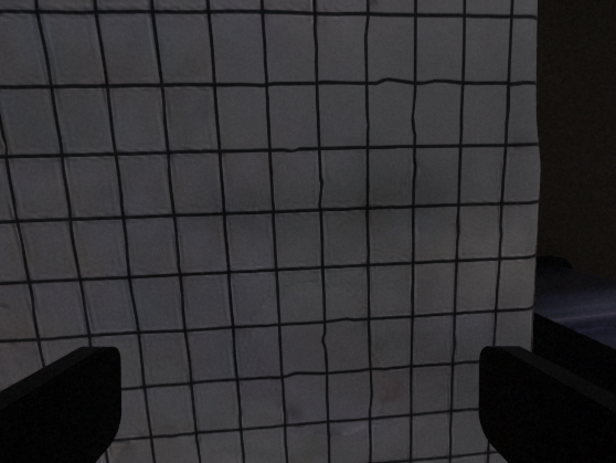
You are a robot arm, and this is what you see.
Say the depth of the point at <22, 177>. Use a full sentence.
Along the camera's viewing axis, the point at <22, 177> is 8.7 in out.
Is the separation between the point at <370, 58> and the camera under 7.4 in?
No.
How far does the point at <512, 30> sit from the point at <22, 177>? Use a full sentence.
The point at <22, 177> and the point at <512, 30> sit about 15.3 in from each other.
